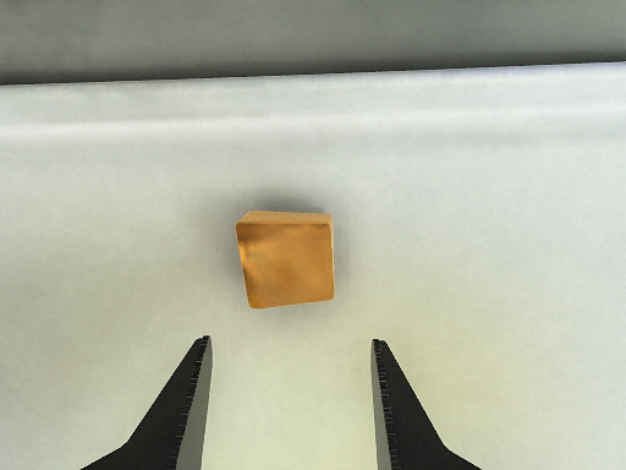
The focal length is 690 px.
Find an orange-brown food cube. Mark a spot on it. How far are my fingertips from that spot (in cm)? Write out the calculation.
Where the fingertips would meet: at (291, 346), depth: about 12.5 cm
Orange-brown food cube: at (301, 260), depth: about 14.1 cm
Ahead = object depth - fingertip depth = 14.1 - 12.5 = 1.6 cm
Right of the fingertips: about 0.1 cm
Down from the fingertips: about -1.5 cm
Distance = sqrt(ahead^2 + right^2 + down^2) = sqrt(1.6^2 + 0.1^2 + (-1.5)^2) = 2.2 cm
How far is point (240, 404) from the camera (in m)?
0.166
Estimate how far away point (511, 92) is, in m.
0.150
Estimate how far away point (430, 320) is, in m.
0.161
